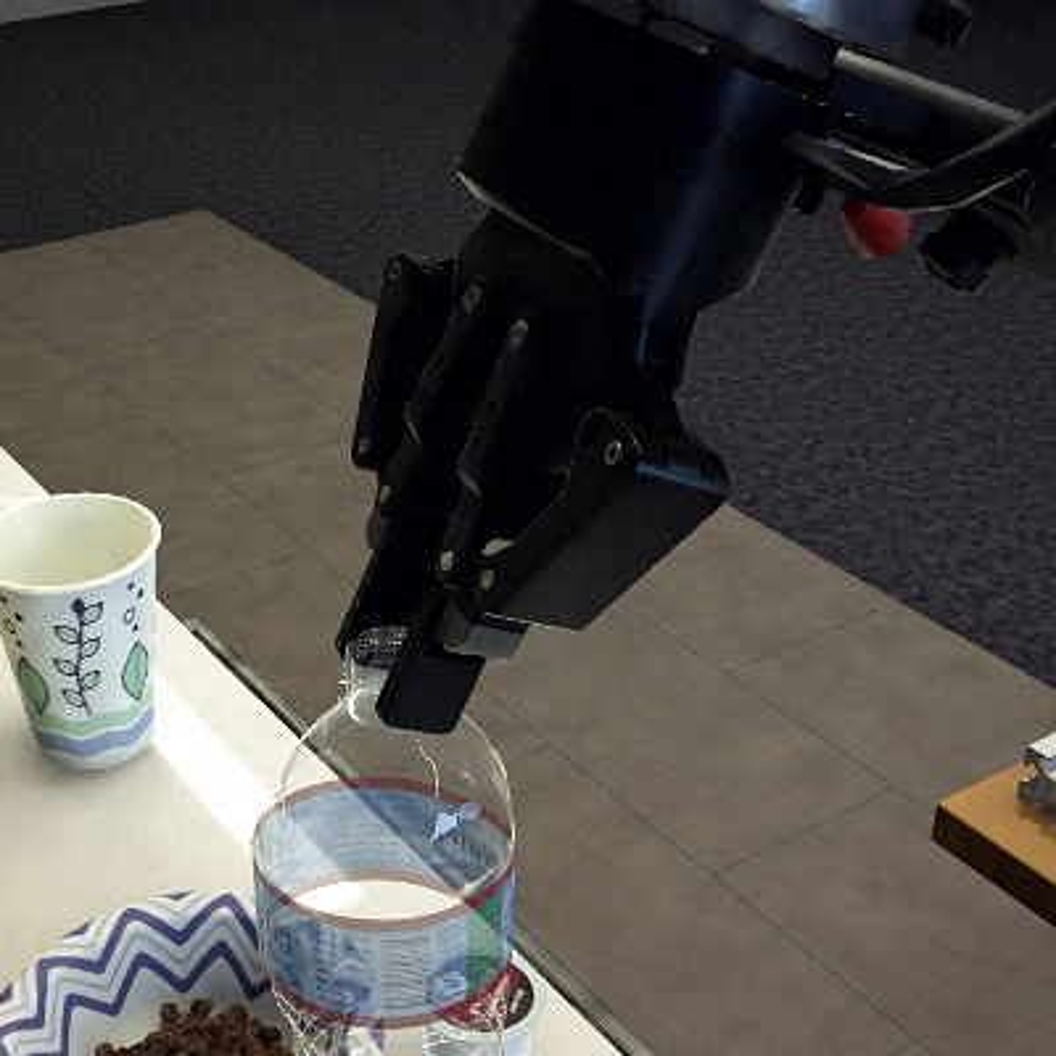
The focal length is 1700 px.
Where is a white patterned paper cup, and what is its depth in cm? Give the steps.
Location: (99, 597)
Opposite edges: (64, 494), (64, 768)
Span in pixels = 768 − 494 = 274 px
Real span ≈ 13.3 cm
Distance = focal length × real span ÷ span in pixels = 1700 × 13.3 ÷ 274 = 82.5 cm
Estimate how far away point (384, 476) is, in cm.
43.8
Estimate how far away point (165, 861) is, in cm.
76.4
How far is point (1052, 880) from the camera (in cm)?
91.0
